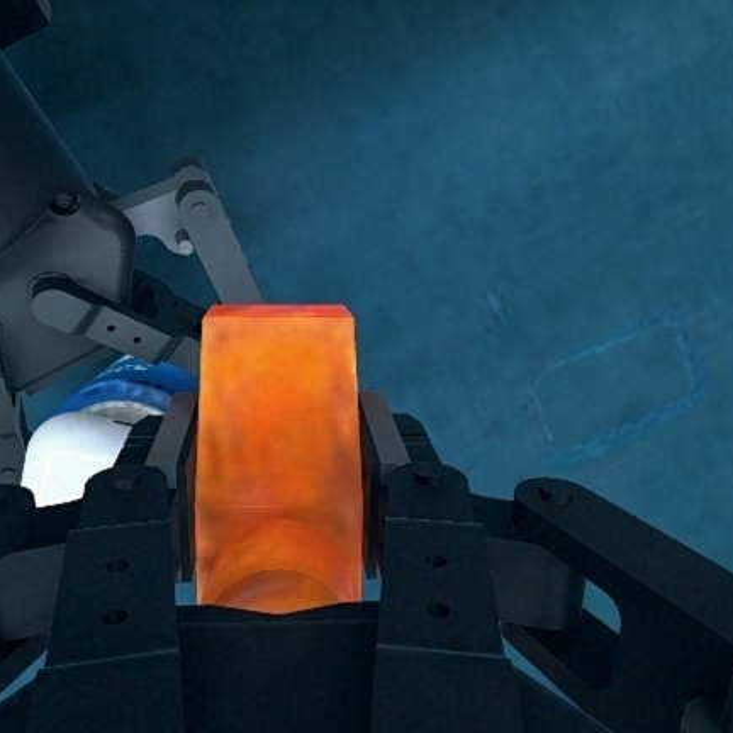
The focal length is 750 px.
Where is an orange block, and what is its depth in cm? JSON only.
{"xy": [263, 397], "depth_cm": 13.8}
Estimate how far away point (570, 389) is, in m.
0.357
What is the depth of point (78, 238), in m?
0.210
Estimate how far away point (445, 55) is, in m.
0.324
